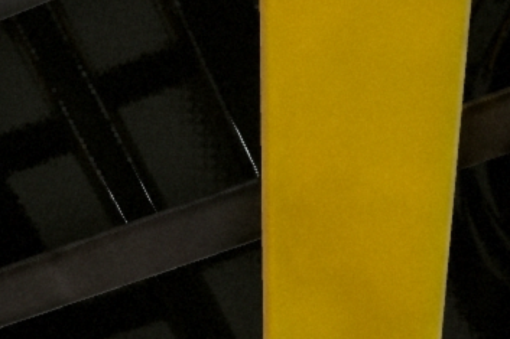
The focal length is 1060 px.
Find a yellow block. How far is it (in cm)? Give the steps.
Pixel: (343, 178)
Edge pixels: (261, 137), (459, 137)
Span in pixels = 459 - 261 = 198 px
Real span ≈ 2.7 cm
Depth = focal length · real span / span in pixels = 1060 · 2.7 / 198 = 14.5 cm
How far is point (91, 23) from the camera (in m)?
0.214
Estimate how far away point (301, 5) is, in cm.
13.5
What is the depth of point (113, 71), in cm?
21.9
